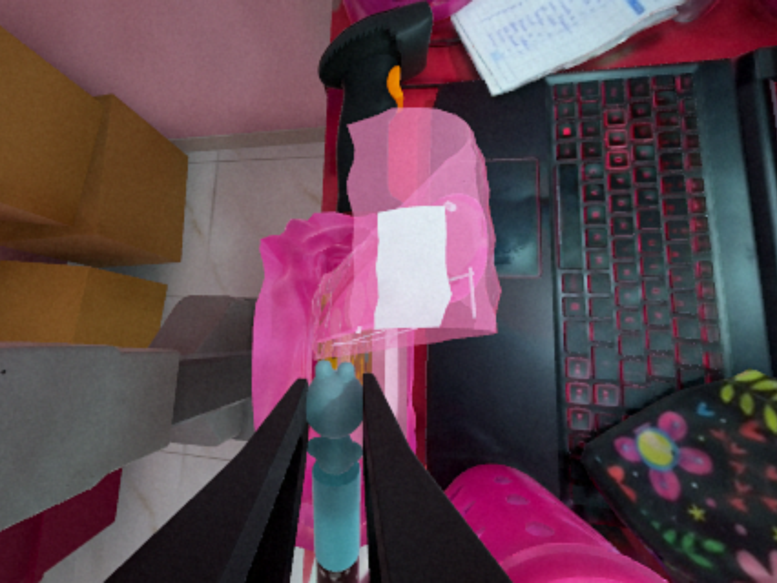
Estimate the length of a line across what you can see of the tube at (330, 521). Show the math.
Real size ≈ 1.4 cm
Edge pixels: (313, 521), (359, 521)
Apparent size = 359 - 313 = 46 px
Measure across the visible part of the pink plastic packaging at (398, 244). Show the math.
Real size ≈ 8.5 cm
Edge pixels: (384, 111), (409, 345)
Apparent size = √((409 - 384)² + (345 - 111)²) = 235 px
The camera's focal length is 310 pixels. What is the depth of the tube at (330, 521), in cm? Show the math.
Distance from the camera = focal length × real size / apparent size = 310 × 1.4 / 46 = 9.4 cm
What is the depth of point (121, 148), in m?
1.206
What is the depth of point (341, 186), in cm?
27.5
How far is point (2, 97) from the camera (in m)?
0.894
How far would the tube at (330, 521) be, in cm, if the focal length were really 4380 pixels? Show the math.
Distance from the camera = focal length × real size / apparent size = 4380 × 1.4 / 46 = 133.3 cm
